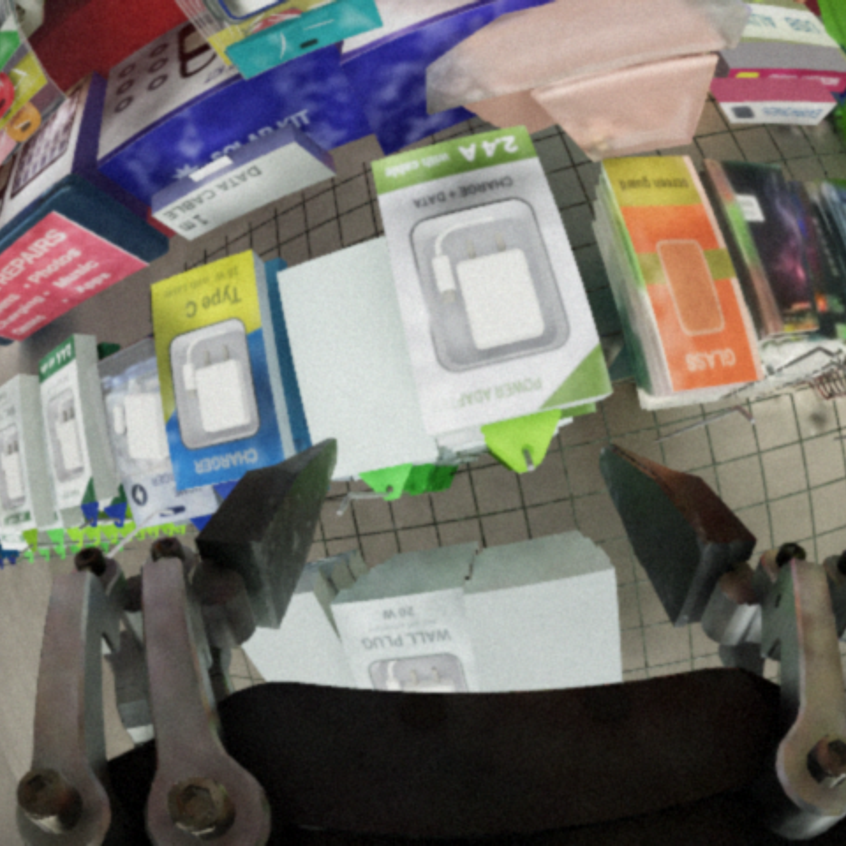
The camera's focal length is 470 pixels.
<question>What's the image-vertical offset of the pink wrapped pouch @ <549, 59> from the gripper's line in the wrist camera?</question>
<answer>7.7 inches up in the wrist view.</answer>
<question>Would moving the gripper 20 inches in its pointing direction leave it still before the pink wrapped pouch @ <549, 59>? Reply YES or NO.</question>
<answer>NO</answer>
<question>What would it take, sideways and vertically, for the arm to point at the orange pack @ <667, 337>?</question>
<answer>5.1 inches right and 0.4 inches up should do it.</answer>
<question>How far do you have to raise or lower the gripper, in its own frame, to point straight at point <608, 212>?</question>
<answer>Roughly 3.5 inches up.</answer>
